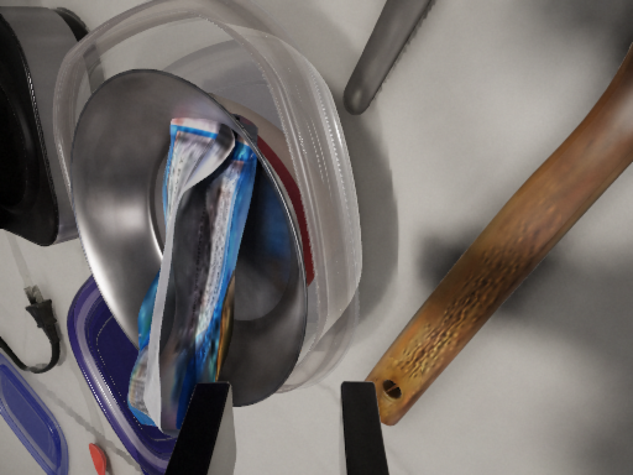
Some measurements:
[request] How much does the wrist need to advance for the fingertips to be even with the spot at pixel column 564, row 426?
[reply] 6.5 centimetres
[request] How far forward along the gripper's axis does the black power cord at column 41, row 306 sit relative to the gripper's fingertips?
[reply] 30.0 centimetres
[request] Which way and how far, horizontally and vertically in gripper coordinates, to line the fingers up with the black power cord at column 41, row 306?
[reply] left: 23.4 centimetres; down: 14.4 centimetres
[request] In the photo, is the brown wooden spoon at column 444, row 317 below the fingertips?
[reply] no
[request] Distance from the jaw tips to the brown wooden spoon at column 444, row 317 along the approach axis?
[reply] 8.2 centimetres
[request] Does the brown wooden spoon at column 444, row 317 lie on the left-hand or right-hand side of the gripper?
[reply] right
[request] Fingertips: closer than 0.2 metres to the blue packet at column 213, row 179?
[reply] yes
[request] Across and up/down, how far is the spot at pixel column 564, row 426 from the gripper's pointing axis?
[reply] right: 10.2 centimetres; down: 6.2 centimetres
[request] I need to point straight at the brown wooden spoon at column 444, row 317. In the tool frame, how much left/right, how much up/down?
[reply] right: 5.6 centimetres; down: 2.4 centimetres
